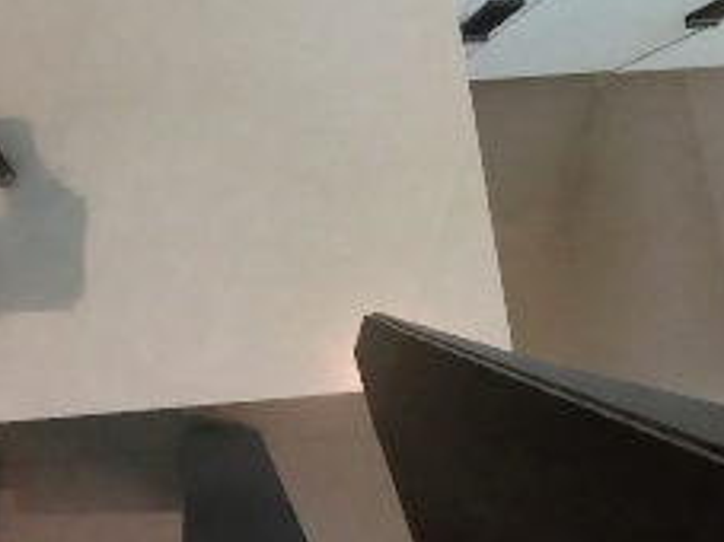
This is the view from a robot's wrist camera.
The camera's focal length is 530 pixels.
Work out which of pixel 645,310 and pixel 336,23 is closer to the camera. Pixel 336,23
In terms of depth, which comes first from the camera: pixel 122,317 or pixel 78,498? Pixel 122,317
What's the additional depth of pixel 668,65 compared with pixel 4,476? 38.9 centimeters
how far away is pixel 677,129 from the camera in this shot 133.9 centimeters
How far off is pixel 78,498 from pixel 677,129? 143.1 centimeters
